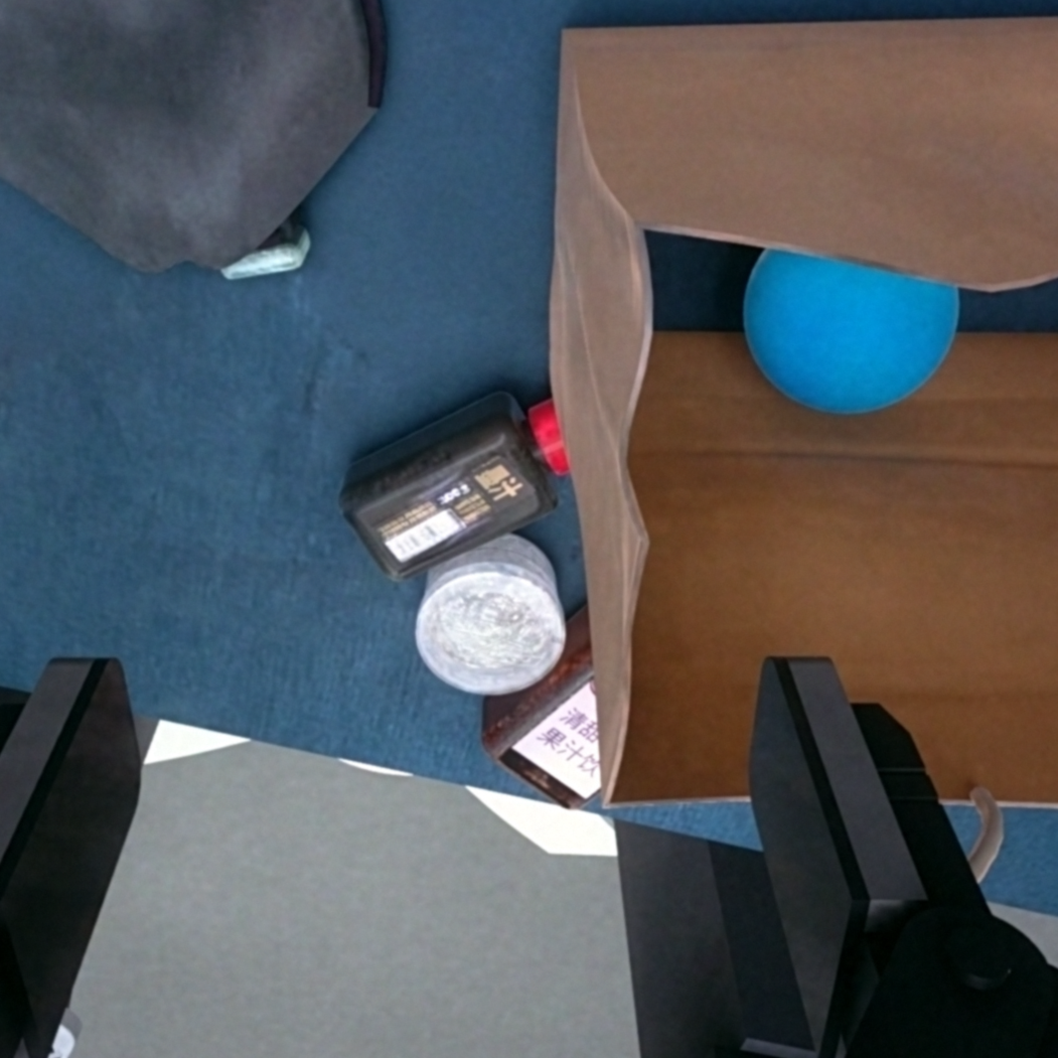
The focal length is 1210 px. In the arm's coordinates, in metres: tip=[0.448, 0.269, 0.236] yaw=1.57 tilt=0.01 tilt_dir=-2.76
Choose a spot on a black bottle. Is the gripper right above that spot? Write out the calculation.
Black bottle: pixel (428, 478)
Where the gripper would land: (479, 129)
Offset right in the image ≈ -0.019 m
Offset up in the image ≈ -0.115 m
Image right, in the arm's axes = (cos(yaw), sin(yaw)) = (cos(1.57), sin(1.57)) = (0.001, 1.000)
Image up, in the arm's axes = (-sin(yaw), cos(yaw)) = (-1.000, 0.001)
Move = offset right × image right + offset up × image up = -0.019 × (0.001, 1.000) + (-0.115) × (-1.000, 0.001) = (0.115, -0.019) m
Goal = tip + move = (0.448, 0.269) + (0.115, -0.019) = (0.563, 0.250) m
Length of the move = √(0.115² + (-0.019)²) = 0.117 m
Lined up (within 0.02 m)? 0.117 ≥ 0.02, so no
